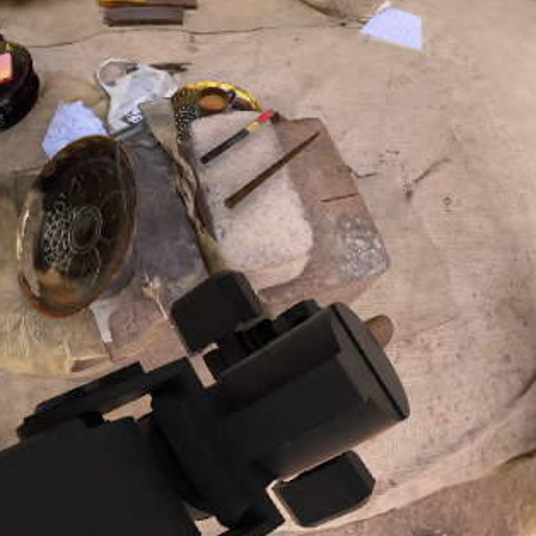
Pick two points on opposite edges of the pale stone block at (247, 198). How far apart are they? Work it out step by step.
Actual size ≈ 21.4 cm
Edge pixels: (216, 114), (279, 284)
Apparent size = √((279 − 216)² + (284 − 114)²) = 181 px
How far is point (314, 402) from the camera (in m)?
0.143
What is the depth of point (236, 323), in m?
0.285
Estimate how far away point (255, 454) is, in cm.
14.8
